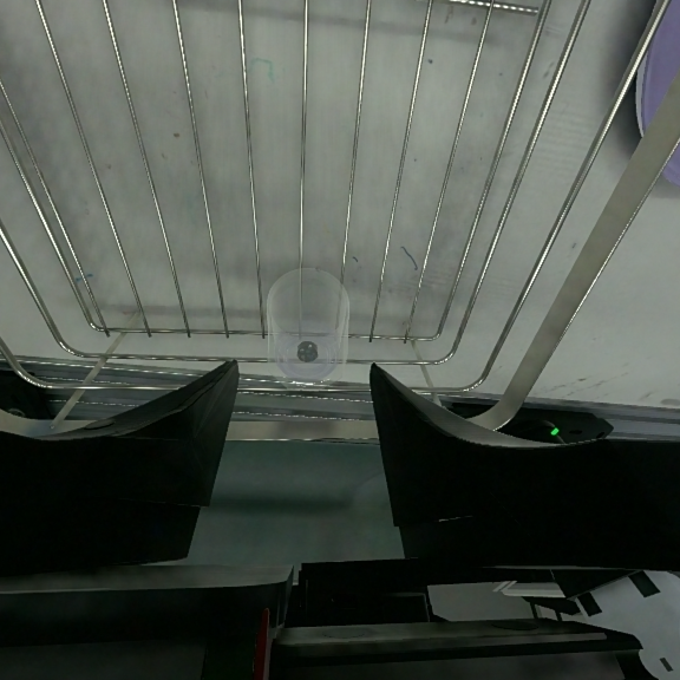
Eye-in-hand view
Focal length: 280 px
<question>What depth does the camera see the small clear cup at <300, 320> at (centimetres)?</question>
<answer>15.1 centimetres.</answer>
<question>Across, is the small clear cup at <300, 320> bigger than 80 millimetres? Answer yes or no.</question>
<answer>No.</answer>
